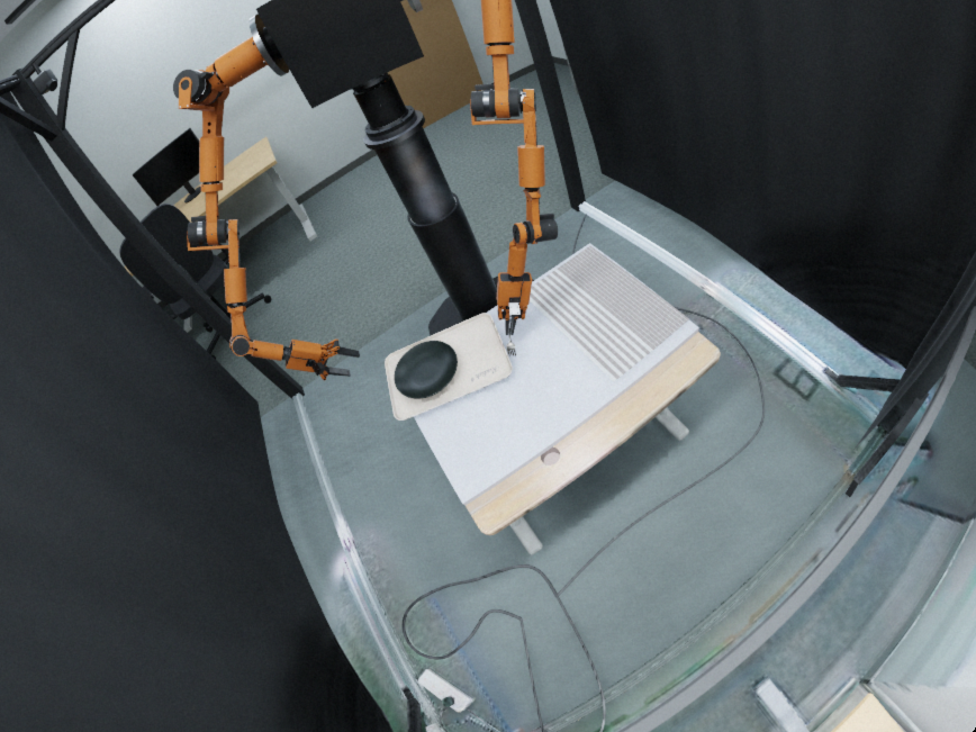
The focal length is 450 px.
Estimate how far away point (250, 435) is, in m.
1.93
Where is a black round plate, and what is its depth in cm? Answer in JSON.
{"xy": [421, 367], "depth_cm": 137.8}
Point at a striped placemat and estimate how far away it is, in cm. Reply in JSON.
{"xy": [587, 298], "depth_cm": 134.7}
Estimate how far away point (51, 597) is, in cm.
44.6
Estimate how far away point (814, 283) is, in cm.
144.4
